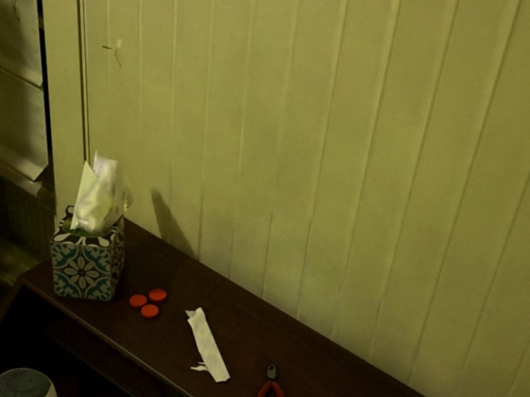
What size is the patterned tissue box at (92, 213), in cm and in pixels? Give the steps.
Physical size ≈ 27.4 cm
Edges: (80, 298), (101, 154)
Size in pixels = √((101 - 80)² + (298 - 154)²) = 146 px
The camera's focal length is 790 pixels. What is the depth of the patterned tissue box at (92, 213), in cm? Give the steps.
Distance from the camera = focal length · physical size / size in pixels = 790 · 27.4 / 146 = 148.3 cm
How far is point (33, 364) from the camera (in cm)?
163.9
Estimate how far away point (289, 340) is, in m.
1.46
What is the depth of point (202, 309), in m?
1.50
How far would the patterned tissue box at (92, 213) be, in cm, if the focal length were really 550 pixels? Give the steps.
Distance from the camera = focal length · physical size / size in pixels = 550 · 27.4 / 146 = 103.2 cm
